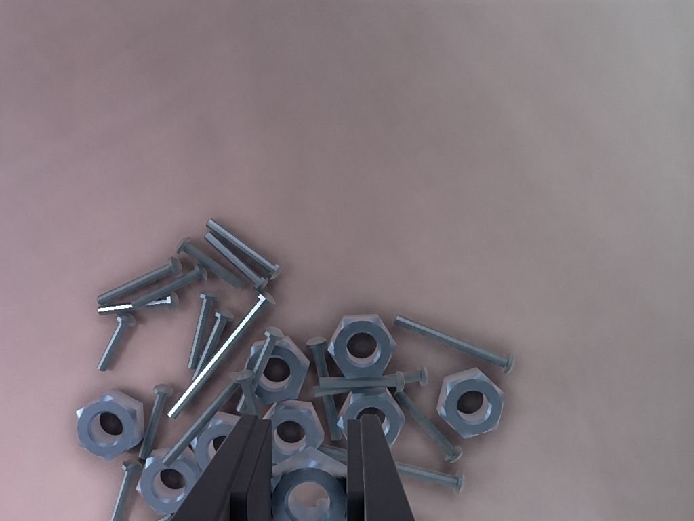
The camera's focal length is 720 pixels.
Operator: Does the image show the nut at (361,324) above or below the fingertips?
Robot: Above
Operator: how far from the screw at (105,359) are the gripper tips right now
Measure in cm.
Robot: 8.6 cm
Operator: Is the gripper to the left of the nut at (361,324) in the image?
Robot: Yes
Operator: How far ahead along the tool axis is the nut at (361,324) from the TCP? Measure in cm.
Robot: 4.9 cm
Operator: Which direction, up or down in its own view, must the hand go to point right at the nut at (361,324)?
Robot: Up
